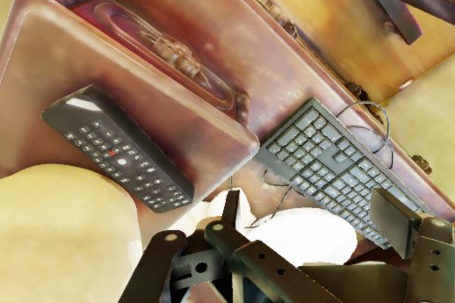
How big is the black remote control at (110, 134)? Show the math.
Real span ≈ 16.0 cm
Opposite edges: (64, 96), (192, 202)
Span in the image = sqrt((192 - 64)^2 + (202 - 96)^2) = 166 px
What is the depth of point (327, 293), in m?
0.070
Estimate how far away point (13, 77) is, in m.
0.222
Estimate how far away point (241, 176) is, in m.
0.480
